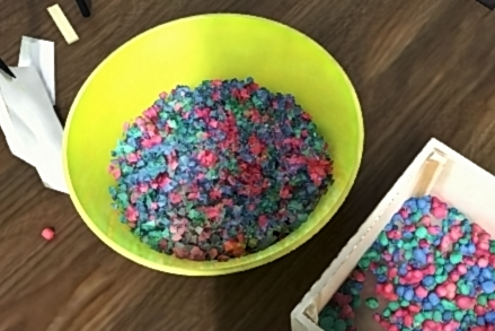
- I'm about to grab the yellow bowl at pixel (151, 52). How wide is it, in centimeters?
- approx. 17.6 centimeters
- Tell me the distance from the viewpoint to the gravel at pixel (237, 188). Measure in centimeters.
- approx. 35.9 centimeters
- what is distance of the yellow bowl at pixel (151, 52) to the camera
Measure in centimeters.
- approx. 37.2 centimeters
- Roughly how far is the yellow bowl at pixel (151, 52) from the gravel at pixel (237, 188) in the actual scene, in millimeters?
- approx. 106 millimeters
